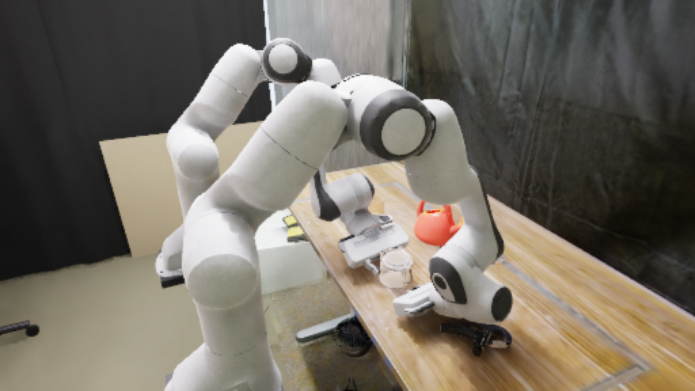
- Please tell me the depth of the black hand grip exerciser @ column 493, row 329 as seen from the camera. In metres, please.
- The camera is 0.93 meters from the black hand grip exerciser @ column 493, row 329.
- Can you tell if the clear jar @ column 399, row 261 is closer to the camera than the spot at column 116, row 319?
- yes
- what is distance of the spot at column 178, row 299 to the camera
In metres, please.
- Roughly 2.39 meters.
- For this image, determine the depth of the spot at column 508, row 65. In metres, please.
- It's 1.41 meters away.
